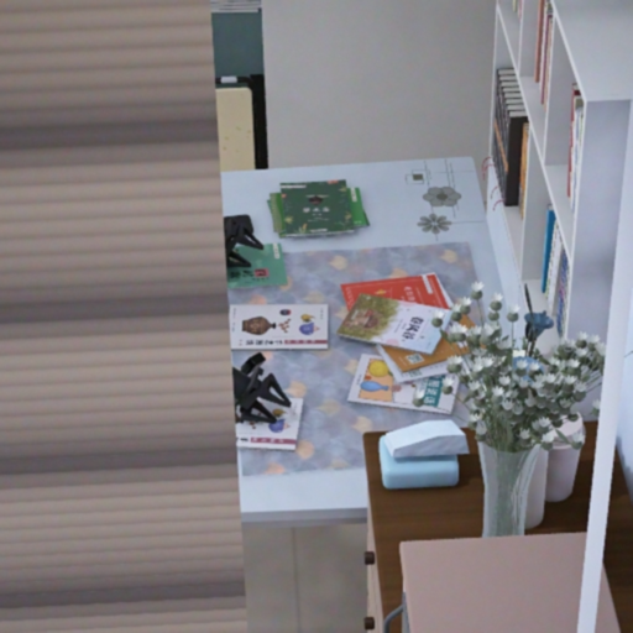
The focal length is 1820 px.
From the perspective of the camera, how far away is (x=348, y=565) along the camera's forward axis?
4617 mm

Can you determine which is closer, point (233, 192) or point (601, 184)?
point (601, 184)

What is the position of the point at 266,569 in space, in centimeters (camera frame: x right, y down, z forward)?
(-12.7, 64.2, 461.2)

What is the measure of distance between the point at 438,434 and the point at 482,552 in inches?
19.37

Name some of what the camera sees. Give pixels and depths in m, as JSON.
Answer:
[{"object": "white book", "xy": [307, 324], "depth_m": 4.190}, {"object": "dark green book", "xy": [320, 208], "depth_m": 4.553}, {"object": "red book", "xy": [416, 293], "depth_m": 4.263}]

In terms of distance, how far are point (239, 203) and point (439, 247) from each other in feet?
1.768

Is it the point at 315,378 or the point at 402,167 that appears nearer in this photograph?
the point at 315,378

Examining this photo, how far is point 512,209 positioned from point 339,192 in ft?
1.833

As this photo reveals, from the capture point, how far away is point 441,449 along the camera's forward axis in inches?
133.29

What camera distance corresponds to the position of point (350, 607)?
14.772 feet

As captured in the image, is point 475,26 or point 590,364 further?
point 475,26

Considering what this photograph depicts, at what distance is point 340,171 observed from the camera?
4716 millimetres

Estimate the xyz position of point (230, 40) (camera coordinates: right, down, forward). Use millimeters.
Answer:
(-267, -859, 5652)

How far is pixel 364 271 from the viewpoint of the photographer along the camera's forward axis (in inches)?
171.66

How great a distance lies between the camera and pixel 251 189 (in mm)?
4655

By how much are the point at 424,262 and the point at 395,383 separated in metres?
0.473

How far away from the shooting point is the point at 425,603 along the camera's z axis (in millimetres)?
2819

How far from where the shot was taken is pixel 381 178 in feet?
15.371
